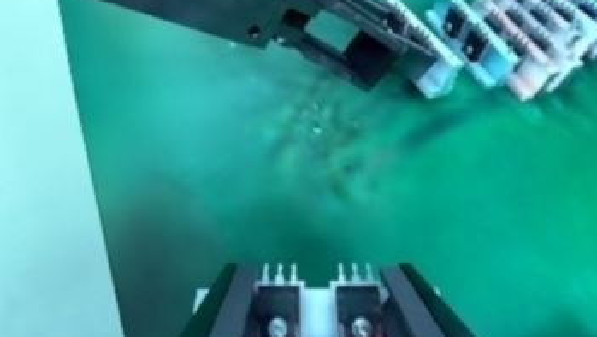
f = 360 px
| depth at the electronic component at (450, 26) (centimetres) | 28.7 |
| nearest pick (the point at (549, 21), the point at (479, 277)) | point at (479, 277) |
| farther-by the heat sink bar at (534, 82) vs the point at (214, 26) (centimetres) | 11.6 |
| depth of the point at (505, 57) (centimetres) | 25.3 |
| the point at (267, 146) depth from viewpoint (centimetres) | 25.2 |
